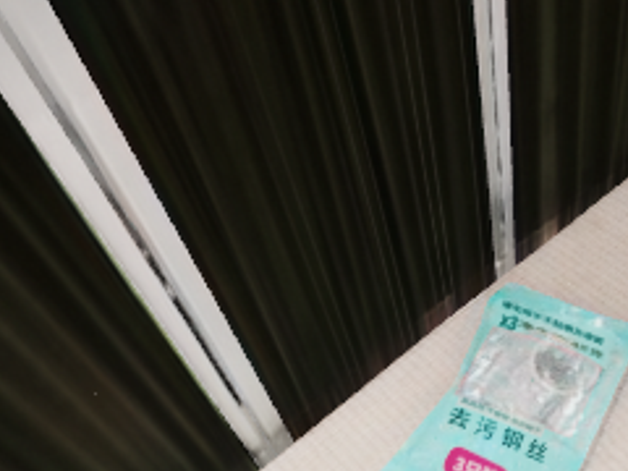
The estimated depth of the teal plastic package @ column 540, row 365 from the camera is 76 centimetres.
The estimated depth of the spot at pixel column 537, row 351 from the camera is 77 centimetres.
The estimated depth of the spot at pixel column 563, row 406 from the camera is 73 centimetres.
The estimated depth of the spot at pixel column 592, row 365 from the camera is 75 centimetres.
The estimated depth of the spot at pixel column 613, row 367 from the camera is 75 centimetres.
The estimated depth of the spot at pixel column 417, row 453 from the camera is 75 centimetres.
